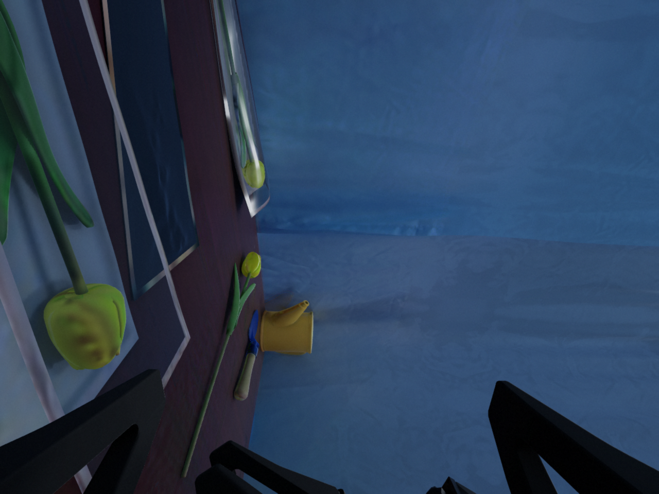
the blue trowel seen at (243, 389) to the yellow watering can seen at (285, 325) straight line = 0.250 metres
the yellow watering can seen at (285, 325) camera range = 0.806 metres
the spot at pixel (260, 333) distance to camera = 0.801 metres
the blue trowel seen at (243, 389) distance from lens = 0.564 metres
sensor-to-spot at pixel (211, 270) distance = 0.427 metres
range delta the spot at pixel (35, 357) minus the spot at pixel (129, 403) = 0.034 metres
